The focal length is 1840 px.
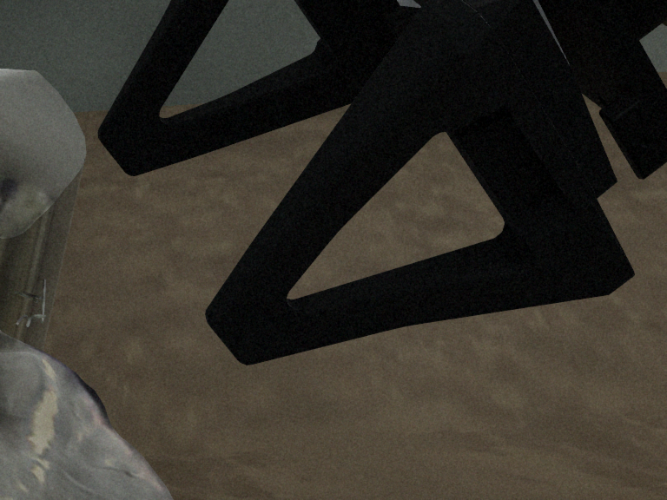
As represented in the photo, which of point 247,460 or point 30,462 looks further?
point 247,460

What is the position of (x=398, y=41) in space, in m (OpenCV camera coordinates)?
(0.012, -0.039, 0.345)

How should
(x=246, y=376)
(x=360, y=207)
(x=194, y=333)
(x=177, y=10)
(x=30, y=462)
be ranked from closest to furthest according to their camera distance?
(x=360, y=207) → (x=177, y=10) → (x=30, y=462) → (x=246, y=376) → (x=194, y=333)

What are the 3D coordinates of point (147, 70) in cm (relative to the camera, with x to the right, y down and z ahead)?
(-4.5, -4.3, 44.2)

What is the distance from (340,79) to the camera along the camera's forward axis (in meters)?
0.46

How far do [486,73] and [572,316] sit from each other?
142.4 cm

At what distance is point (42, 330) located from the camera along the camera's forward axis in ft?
3.33

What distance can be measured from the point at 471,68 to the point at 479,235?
1688 millimetres

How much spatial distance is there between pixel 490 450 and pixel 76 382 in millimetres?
613

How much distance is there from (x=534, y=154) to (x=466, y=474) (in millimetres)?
1067

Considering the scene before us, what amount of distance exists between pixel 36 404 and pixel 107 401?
0.78 m

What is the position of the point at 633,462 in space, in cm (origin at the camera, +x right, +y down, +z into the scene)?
(22.9, 16.2, 140.3)

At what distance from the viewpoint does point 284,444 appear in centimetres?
147.1

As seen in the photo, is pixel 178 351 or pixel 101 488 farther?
pixel 178 351

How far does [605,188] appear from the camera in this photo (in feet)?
1.15

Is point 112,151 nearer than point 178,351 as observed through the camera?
Yes

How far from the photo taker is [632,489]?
1.36m

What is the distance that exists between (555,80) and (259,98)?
0.437 feet

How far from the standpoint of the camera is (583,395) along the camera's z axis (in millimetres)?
1541

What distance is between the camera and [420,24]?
34.1 centimetres

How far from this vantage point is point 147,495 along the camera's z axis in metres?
0.83

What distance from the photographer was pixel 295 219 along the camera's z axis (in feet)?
1.14

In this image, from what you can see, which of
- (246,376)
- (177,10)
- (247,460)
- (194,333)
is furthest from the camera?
(194,333)
